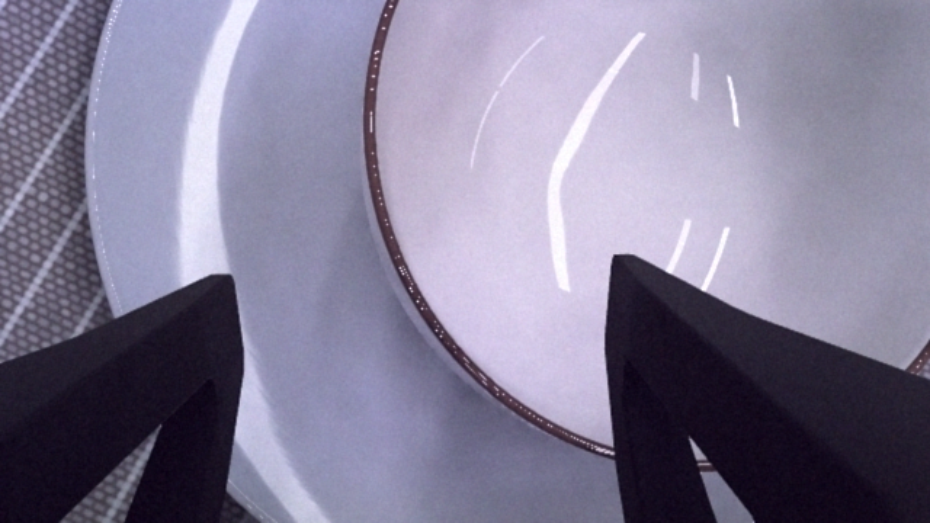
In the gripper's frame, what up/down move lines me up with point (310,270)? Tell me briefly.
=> It's 46 mm down in the gripper's frame.
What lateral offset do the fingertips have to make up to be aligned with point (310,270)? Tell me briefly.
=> Just about 28 mm left.
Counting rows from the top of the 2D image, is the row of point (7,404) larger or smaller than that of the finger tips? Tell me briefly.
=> The row number is larger for point (7,404).
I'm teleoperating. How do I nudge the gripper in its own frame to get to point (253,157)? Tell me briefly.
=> You'd move 41 mm left, 25 mm down and 96 mm forward.
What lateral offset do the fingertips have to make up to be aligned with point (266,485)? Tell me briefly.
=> Just about 35 mm left.
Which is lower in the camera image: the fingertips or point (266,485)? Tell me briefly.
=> In the camera image, point (266,485) appears lower than the fingertips.
